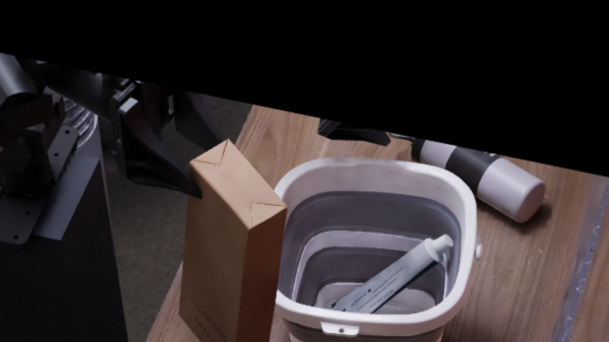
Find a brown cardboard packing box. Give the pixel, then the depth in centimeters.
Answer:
[235, 249], 240.1 centimeters

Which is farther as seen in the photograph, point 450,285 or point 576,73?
point 450,285

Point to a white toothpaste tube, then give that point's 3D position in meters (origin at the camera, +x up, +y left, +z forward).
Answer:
(403, 277), at (-0.122, -0.113, 2.839)

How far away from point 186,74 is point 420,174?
5.865 ft

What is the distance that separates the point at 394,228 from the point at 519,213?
195mm

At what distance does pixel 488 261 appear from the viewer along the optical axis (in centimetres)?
298.5

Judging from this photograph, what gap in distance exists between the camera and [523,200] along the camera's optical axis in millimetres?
2983

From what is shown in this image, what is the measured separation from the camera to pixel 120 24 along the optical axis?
1.031 m

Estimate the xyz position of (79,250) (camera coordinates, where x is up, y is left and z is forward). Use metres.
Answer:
(-0.100, 0.283, 3.120)

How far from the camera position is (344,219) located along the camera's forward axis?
2.875 m

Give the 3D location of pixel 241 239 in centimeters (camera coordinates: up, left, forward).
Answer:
(-6.6, 6.0, 237.8)

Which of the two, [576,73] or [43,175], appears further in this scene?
[43,175]

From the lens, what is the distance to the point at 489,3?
1010 mm

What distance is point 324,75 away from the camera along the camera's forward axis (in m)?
1.015

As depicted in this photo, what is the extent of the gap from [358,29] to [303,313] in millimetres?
1692

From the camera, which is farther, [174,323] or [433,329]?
[174,323]

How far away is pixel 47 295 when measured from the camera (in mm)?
3134

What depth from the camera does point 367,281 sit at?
2.893 m

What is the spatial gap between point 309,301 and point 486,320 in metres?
0.212
